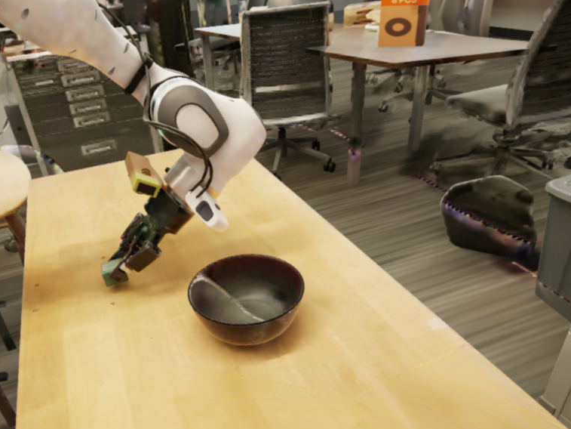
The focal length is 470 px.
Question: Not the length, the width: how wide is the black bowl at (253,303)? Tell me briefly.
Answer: Around 165mm, I'd say.

